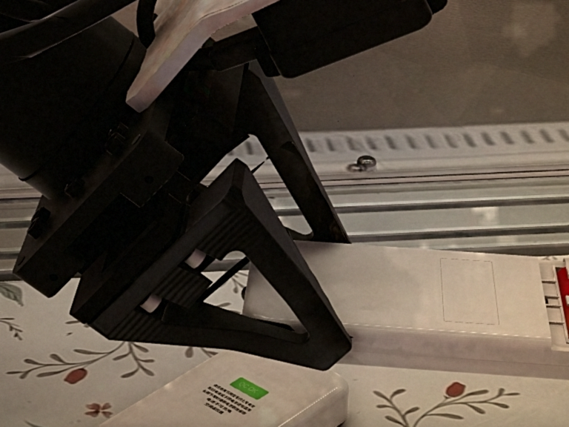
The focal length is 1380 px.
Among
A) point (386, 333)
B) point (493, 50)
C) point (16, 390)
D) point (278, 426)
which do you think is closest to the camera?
point (386, 333)

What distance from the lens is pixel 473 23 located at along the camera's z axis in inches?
36.05

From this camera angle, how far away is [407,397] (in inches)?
21.74

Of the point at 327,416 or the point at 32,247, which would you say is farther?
the point at 327,416

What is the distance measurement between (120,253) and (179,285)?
0.068ft

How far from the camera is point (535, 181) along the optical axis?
0.722 metres

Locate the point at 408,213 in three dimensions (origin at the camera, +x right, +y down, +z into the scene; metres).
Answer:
(0.062, 0.000, 0.688)

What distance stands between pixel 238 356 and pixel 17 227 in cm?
18.3

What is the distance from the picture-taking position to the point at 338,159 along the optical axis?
0.725m

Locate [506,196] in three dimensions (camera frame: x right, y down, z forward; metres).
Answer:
(0.114, -0.009, 0.706)

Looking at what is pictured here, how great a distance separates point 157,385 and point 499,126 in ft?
0.966

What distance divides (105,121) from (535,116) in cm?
42.0

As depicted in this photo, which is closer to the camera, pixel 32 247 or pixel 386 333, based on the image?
pixel 32 247

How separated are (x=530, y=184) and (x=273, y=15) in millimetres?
351

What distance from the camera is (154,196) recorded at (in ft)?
1.352

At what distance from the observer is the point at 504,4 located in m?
0.951

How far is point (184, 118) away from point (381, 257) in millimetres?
103

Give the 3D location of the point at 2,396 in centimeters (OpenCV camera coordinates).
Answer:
(-11.2, 7.3, 54.9)

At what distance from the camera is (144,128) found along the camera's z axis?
38.7 cm

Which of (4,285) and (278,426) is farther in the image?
(4,285)

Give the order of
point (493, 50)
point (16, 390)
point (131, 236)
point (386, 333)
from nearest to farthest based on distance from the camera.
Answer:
point (131, 236) < point (386, 333) < point (16, 390) < point (493, 50)

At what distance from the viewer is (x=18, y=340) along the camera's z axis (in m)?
0.583

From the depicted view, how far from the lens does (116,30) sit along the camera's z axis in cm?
41.9
